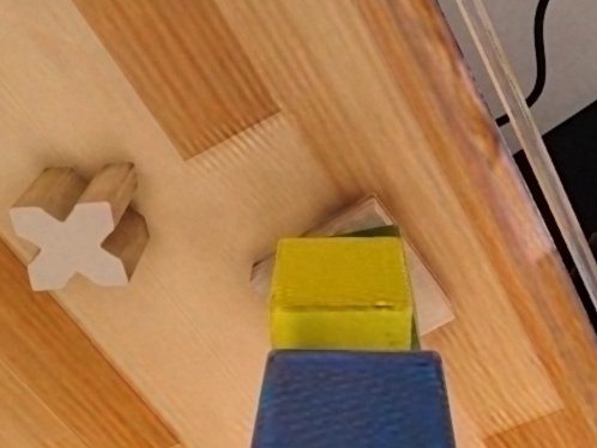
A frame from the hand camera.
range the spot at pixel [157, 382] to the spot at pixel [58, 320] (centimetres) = 3.7
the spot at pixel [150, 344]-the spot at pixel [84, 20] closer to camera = spot at pixel [84, 20]
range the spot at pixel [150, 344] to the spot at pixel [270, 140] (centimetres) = 7.9
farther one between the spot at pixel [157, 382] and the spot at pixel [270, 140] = spot at pixel [157, 382]
